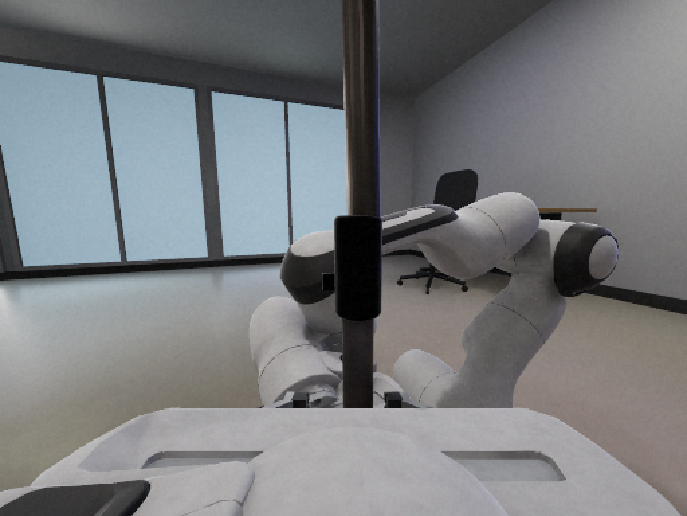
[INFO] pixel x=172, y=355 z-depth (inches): 52.2
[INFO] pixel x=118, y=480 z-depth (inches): 2.8
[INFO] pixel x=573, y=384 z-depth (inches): 42.1
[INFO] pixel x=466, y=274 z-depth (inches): 15.9
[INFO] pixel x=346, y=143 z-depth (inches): 5.8
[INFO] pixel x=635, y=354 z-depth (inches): 51.3
